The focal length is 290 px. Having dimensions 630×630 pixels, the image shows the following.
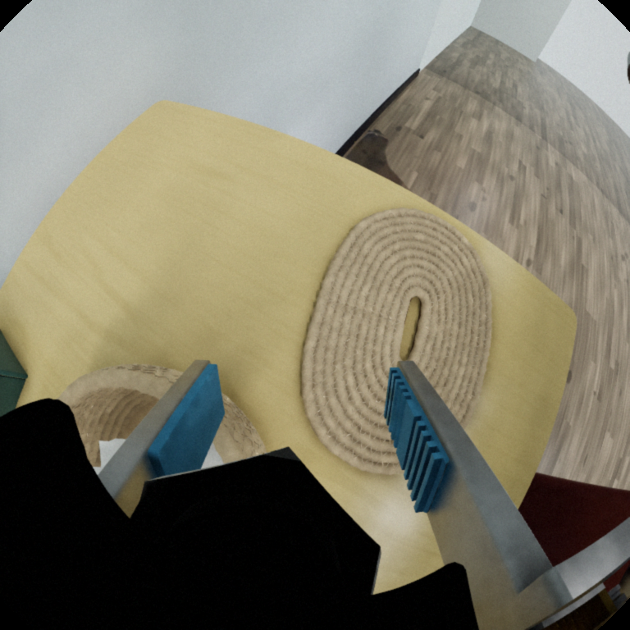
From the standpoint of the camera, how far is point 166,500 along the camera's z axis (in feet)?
0.05

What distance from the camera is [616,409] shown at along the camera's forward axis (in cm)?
95.8

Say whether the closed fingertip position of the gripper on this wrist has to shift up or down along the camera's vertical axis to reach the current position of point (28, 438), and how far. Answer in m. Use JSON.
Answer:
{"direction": "up", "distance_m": 0.020}

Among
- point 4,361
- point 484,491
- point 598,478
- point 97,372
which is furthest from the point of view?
point 598,478

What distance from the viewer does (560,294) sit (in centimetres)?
110.5

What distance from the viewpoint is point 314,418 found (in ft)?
0.66

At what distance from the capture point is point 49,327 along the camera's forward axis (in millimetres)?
208

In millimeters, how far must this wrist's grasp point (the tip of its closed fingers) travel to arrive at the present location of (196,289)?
165

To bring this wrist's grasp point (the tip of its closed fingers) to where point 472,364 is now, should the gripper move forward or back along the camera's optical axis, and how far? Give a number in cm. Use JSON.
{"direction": "forward", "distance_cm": 11.7}

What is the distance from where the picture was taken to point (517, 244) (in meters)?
1.16

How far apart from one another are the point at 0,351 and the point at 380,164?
142.4 cm

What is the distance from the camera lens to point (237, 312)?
0.734 feet

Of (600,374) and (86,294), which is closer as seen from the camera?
(86,294)

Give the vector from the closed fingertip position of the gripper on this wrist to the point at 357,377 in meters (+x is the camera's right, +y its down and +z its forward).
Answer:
(0.035, 0.019, 0.110)

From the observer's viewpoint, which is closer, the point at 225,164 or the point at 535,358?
the point at 535,358

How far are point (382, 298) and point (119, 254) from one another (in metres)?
0.24

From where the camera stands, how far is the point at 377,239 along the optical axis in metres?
0.24

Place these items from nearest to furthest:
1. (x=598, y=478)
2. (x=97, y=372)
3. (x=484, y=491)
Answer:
(x=484, y=491) < (x=97, y=372) < (x=598, y=478)

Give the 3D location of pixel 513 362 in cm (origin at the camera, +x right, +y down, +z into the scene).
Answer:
(18.4, 4.4, 22.6)

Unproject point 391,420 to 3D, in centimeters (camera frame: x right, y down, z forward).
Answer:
(2.5, 3.5, 8.9)

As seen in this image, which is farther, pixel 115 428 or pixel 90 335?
pixel 90 335

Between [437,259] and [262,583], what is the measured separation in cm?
26.1

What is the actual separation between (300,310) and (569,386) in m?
1.48

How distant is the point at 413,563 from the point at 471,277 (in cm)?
26.0

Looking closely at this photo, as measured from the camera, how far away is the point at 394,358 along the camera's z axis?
214 mm

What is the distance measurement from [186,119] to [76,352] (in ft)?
0.97

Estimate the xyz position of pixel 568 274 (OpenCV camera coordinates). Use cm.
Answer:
(136.1, -21.8, 114.4)
